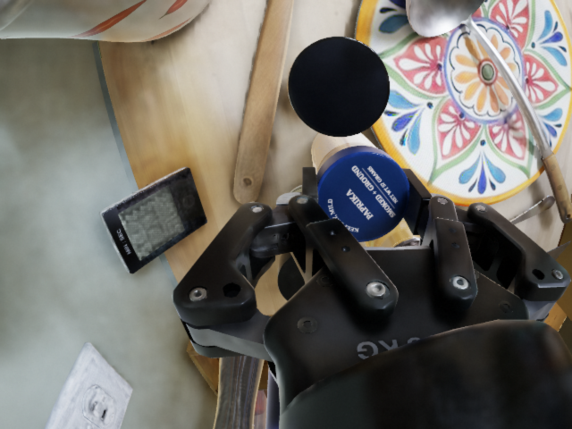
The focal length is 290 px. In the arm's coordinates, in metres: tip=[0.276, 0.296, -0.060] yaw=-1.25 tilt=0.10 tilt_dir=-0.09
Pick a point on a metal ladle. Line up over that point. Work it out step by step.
Metal ladle: pixel (452, 11)
Spot straight below the gripper: (351, 174)
Offset right in the picture: about 0.105 m
Offset up in the picture: about 0.128 m
Picture right, in the arm's axes = (cos(yaw), sin(yaw)) = (cos(-1.25), sin(-1.25)) = (0.315, -0.949)
Picture up, in the arm's axes = (-sin(yaw), cos(yaw)) = (0.949, 0.315)
Move = offset right * picture right + offset up * picture up = 0.105 * (0.315, -0.949) + 0.128 * (0.949, 0.315) = (0.155, -0.059) m
Target = tip + move = (0.276, 0.296) + (0.155, -0.059) = (0.431, 0.237) m
Length of the move = sqrt(0.155^2 + (-0.059)^2) = 0.166 m
Lined up before the move (within 0.02 m)? 0.166 >= 0.02, so no
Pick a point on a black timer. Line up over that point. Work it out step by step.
Black timer: pixel (161, 200)
Spot straight below the gripper: (351, 174)
Offset right in the picture: about -0.144 m
Offset up in the picture: about -0.032 m
Picture right, in the arm's axes = (cos(yaw), sin(yaw)) = (cos(-1.25), sin(-1.25)) = (0.315, -0.949)
Picture up, in the arm's axes = (-sin(yaw), cos(yaw)) = (0.949, 0.315)
Move = offset right * picture right + offset up * picture up = -0.144 * (0.315, -0.949) + (-0.032) * (0.949, 0.315) = (-0.076, 0.127) m
Target = tip + move = (0.276, 0.296) + (-0.076, 0.127) = (0.200, 0.423) m
Length of the move = sqrt((-0.076)^2 + 0.127^2) = 0.148 m
Lined up before the move (within 0.02 m)? 0.148 >= 0.02, so no
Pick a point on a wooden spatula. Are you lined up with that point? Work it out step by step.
Wooden spatula: pixel (273, 23)
Spot straight below the gripper: (351, 174)
Offset right in the picture: about -0.047 m
Offset up in the picture: about 0.103 m
Picture right, in the arm's axes = (cos(yaw), sin(yaw)) = (cos(-1.25), sin(-1.25)) = (0.315, -0.949)
Picture up, in the arm's axes = (-sin(yaw), cos(yaw)) = (0.949, 0.315)
Move = offset right * picture right + offset up * picture up = -0.047 * (0.315, -0.949) + 0.103 * (0.949, 0.315) = (0.083, 0.077) m
Target = tip + move = (0.276, 0.296) + (0.083, 0.077) = (0.359, 0.373) m
Length of the move = sqrt(0.083^2 + 0.077^2) = 0.113 m
Lined up (within 0.02 m)? 0.113 >= 0.02, so no
